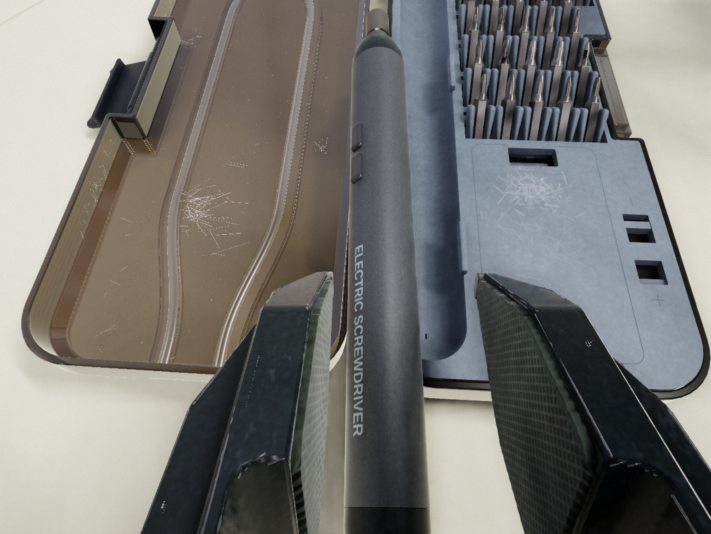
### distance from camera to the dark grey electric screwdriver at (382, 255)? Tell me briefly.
Around 105 mm.

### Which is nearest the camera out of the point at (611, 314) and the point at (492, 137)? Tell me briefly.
Closer: the point at (611, 314)

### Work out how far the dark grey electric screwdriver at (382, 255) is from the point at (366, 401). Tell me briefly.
approx 32 mm

